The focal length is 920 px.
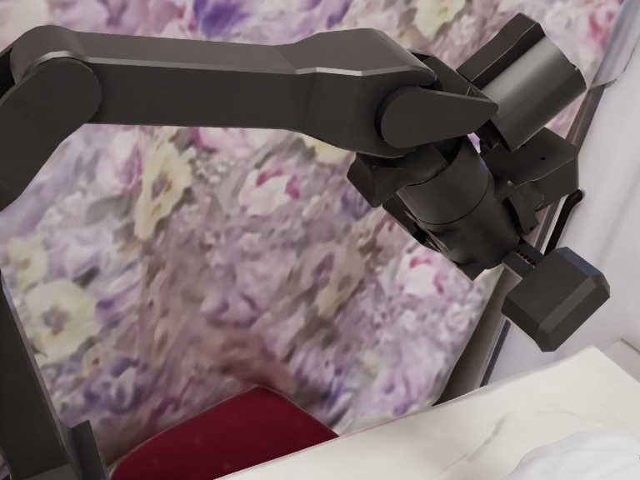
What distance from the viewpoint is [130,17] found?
793 millimetres

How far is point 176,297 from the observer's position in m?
1.070

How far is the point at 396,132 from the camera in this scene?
513 millimetres

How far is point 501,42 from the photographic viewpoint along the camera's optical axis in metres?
0.556

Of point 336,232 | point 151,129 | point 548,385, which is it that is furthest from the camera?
point 336,232

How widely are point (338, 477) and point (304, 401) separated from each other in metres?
0.457

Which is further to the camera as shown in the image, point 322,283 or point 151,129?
point 322,283

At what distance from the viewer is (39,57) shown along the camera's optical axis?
1.421 ft

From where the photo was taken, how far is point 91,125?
2.719 ft

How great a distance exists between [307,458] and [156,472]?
29.0cm

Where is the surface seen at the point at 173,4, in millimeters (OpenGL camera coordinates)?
(-130, 209, -819)

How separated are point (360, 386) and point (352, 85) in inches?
36.27

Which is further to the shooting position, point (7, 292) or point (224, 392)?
point (224, 392)

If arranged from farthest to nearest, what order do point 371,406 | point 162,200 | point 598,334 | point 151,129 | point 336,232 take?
point 371,406 > point 598,334 > point 336,232 > point 162,200 > point 151,129

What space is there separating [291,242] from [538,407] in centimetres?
33.5

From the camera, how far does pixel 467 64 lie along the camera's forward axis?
0.561 meters

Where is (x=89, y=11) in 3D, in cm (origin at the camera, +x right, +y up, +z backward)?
(-19.0, 18.9, -76.3)

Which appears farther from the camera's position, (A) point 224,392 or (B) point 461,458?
(A) point 224,392

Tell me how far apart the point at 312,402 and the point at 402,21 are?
0.580m

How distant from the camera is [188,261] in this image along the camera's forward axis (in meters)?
1.050

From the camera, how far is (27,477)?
1.862 ft

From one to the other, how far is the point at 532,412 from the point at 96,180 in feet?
1.705

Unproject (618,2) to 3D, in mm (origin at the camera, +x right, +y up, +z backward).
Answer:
(344, 273, -1065)
